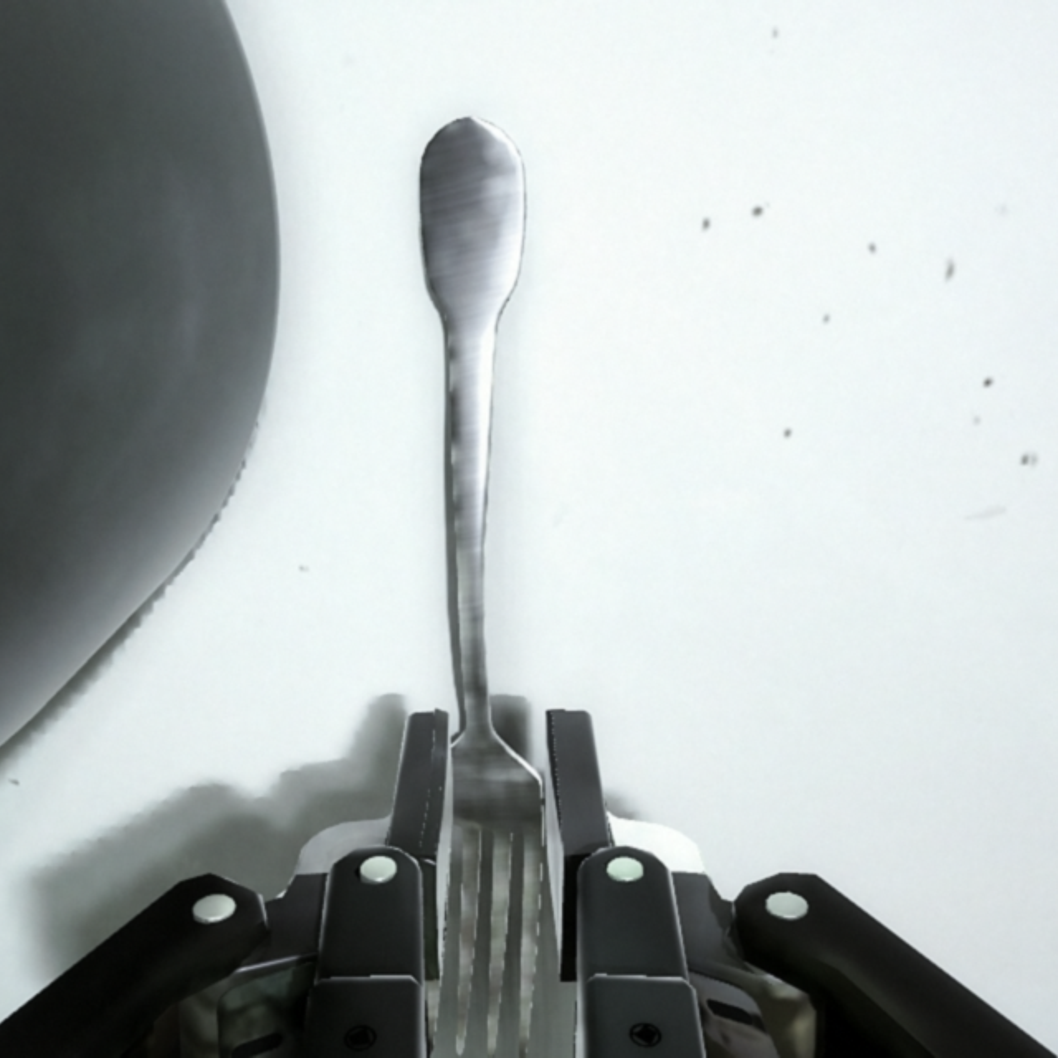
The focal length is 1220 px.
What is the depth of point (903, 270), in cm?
18.9
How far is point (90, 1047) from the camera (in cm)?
12.2
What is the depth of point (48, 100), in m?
0.131
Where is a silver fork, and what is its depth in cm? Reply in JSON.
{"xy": [455, 195], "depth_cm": 19.8}
